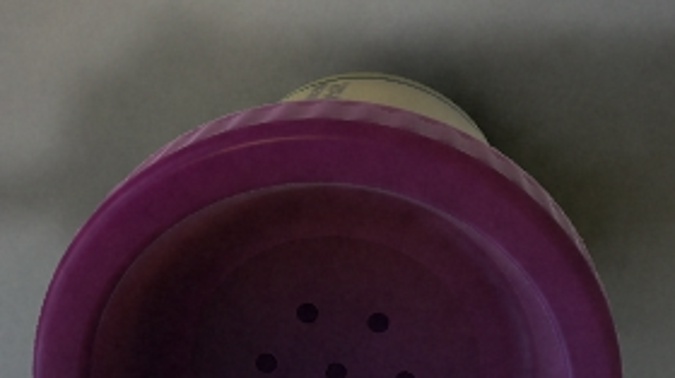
[INFO] farther object (point (459, 256) | point (444, 18)): Point (444, 18)
[INFO] point (263, 357) distance to camera: 0.087 m
[INFO] point (309, 287) camera range: 0.084 m
[INFO] farther from viewpoint point (608, 37) vs point (273, 287): Point (608, 37)
[INFO] range to point (290, 196): 0.082 m
[INFO] Euclidean distance point (263, 357) to point (273, 287): 0.007 m
